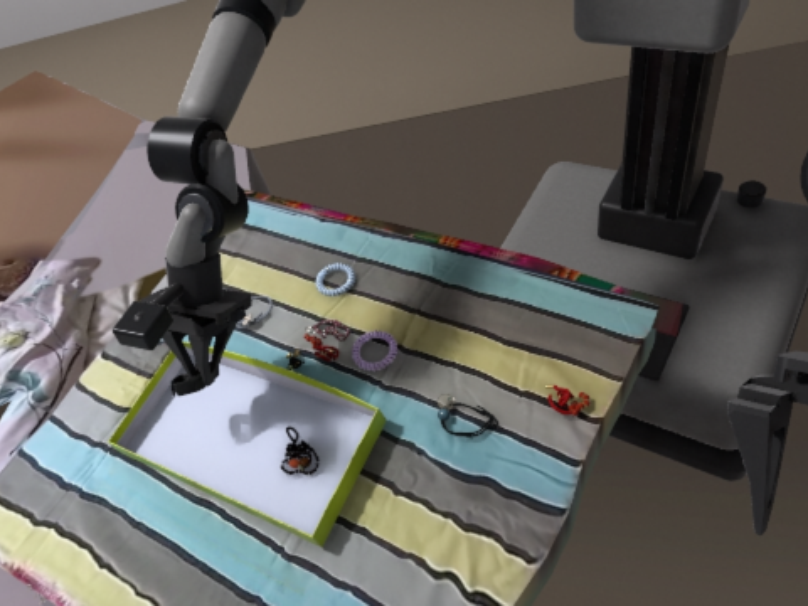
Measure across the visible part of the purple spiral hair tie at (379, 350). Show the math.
Actual size ≈ 5.3 cm
Opposite edges: (352, 350), (396, 350)
Size in the image = 396 − 352 = 44 px
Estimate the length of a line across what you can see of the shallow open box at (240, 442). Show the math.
Actual size ≈ 16.6 cm
Opposite edges: (215, 497), (277, 367)
Size in the image = √((277 − 215)² + (497 − 367)²) = 144 px
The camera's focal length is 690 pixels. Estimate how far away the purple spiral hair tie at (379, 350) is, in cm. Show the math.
Depth = focal length × actual size / size in the image = 690 × 5.3 / 44 = 83.1 cm
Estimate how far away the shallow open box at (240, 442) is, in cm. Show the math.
Depth = focal length × actual size / size in the image = 690 × 16.6 / 144 = 79.5 cm
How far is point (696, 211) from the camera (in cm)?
108.9
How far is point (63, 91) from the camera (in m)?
1.518
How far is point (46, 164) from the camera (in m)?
1.349
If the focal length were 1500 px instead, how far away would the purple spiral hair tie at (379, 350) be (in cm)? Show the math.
Depth = focal length × actual size / size in the image = 1500 × 5.3 / 44 = 180.7 cm
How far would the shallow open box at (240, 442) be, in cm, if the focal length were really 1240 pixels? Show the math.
Depth = focal length × actual size / size in the image = 1240 × 16.6 / 144 = 142.9 cm
